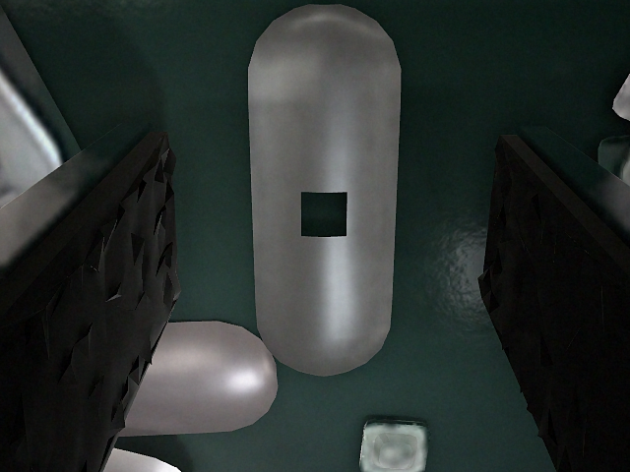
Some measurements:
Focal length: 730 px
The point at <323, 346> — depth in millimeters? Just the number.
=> 107
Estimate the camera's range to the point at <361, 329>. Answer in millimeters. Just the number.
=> 106
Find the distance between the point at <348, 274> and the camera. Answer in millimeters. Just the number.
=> 103
